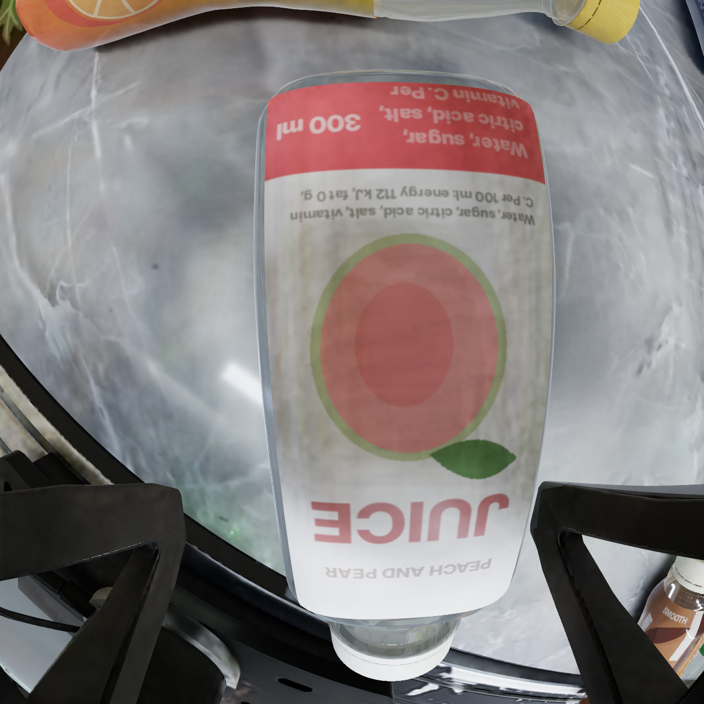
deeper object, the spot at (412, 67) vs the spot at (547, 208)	spot at (412, 67)
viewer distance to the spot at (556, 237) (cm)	10.0
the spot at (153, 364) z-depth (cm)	11.1
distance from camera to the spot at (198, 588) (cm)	11.8
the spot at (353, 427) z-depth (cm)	5.4
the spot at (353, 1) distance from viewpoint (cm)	6.8
